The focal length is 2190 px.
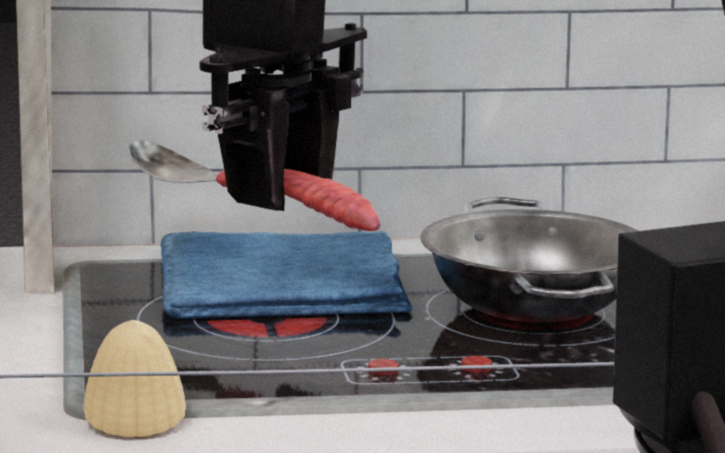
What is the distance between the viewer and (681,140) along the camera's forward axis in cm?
105.4

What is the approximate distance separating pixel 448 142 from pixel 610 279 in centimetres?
16.9

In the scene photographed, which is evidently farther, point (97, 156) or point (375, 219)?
point (97, 156)

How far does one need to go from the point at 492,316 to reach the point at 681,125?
18.6cm

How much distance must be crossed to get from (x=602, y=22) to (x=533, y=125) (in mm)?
58

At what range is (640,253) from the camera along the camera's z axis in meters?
0.554

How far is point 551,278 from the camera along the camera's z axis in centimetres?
88.0

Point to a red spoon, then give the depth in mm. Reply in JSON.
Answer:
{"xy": [350, 203], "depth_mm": 894}

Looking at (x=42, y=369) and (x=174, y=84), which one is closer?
(x=42, y=369)

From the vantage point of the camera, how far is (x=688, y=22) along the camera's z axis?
1.038 m

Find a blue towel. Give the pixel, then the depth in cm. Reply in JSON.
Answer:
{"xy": [251, 263], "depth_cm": 96.0}

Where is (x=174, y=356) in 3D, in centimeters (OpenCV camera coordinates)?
(-7.4, 5.1, 86.4)

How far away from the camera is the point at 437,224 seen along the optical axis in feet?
3.091

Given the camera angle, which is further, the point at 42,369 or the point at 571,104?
the point at 571,104

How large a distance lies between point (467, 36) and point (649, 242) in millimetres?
477

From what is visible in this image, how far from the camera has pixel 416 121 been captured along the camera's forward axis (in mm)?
1033

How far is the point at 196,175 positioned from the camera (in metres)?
0.958

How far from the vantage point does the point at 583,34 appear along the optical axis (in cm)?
103.3

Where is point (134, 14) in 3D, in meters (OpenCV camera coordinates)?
(-0.104, -0.097, 1.000)

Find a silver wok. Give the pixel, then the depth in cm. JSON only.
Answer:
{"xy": [577, 283], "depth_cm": 88.4}
